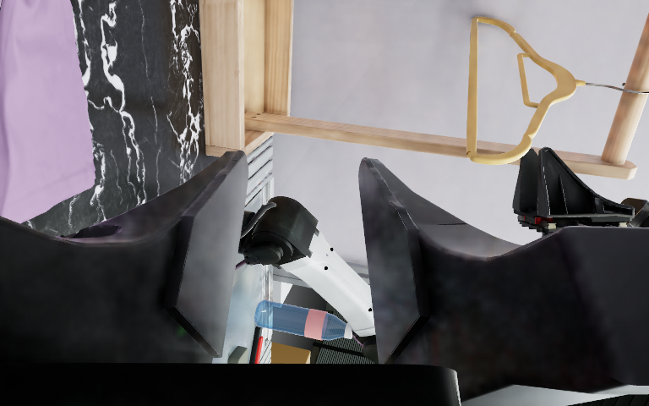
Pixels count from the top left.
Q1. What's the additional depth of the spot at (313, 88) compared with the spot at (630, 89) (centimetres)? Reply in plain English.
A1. Something like 30.6 cm.

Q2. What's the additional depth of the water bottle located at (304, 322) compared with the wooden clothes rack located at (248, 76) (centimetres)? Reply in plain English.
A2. Something like 22.1 cm.

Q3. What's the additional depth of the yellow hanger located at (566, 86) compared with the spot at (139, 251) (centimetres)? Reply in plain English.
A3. Something like 51.6 cm.

